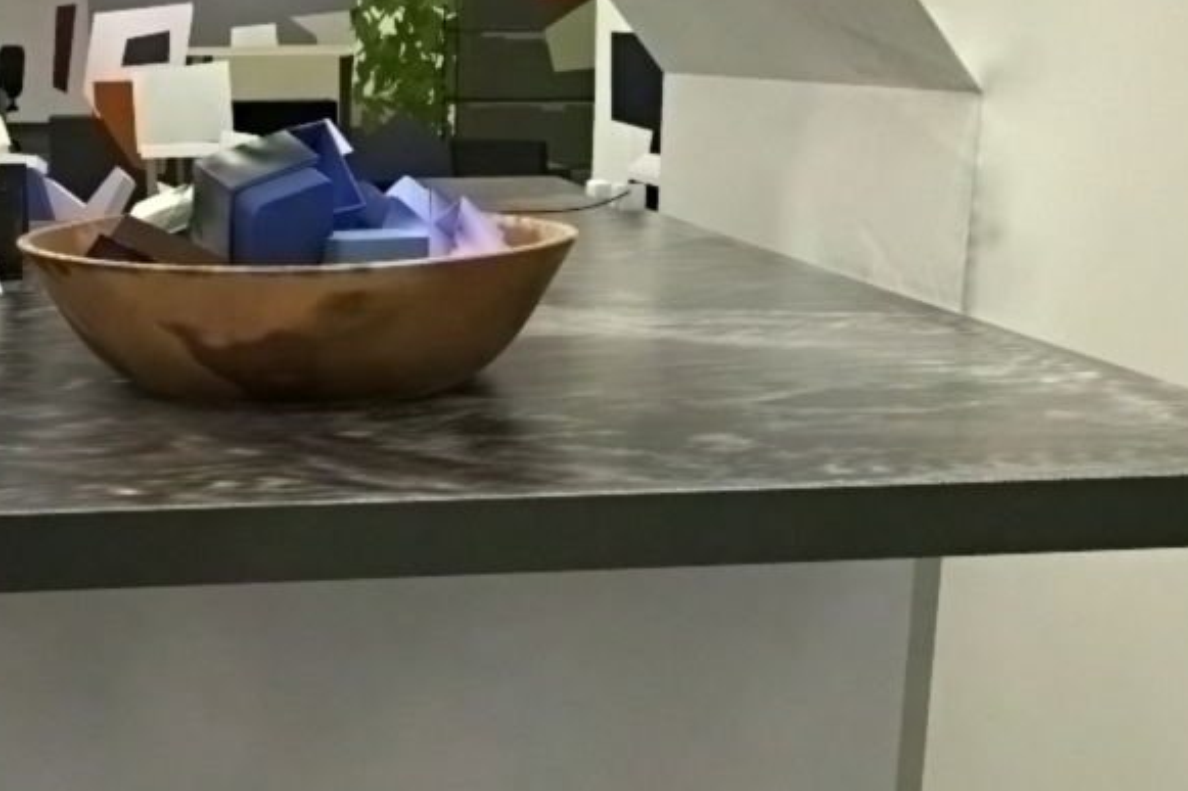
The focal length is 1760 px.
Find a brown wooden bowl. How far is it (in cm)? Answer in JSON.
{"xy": [234, 358], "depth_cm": 99.7}
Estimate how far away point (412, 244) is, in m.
1.052
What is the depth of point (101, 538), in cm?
81.7
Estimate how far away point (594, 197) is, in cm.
230.1
